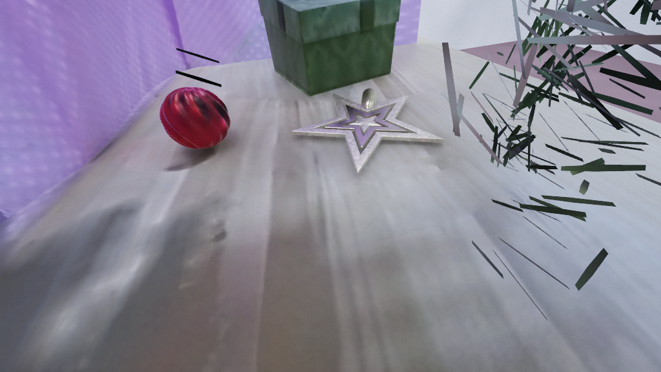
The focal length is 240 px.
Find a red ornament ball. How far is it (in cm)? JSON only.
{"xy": [192, 129], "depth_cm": 21.5}
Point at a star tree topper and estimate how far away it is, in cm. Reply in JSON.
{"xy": [385, 133], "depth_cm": 23.9}
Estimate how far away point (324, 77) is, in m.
0.33
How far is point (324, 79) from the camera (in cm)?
33.3
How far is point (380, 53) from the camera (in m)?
0.35
